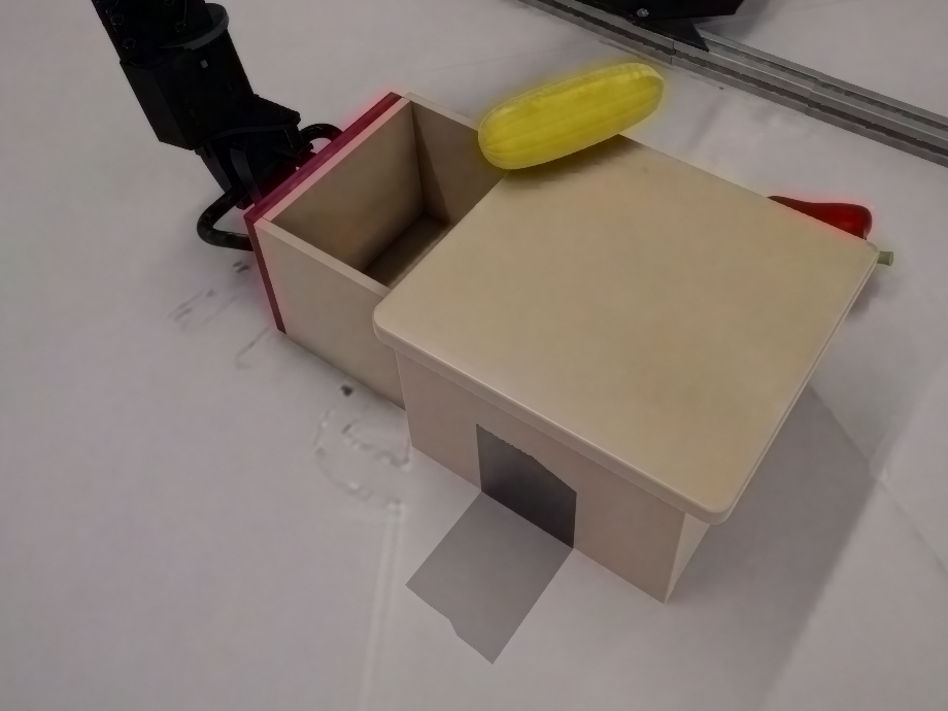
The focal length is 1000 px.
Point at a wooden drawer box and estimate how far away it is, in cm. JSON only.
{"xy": [693, 341], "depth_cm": 38.6}
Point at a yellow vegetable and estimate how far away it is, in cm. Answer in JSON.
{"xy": [579, 106], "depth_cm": 43.7}
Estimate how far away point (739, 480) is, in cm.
34.6
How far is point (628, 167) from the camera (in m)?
0.453
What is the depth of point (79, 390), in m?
0.498
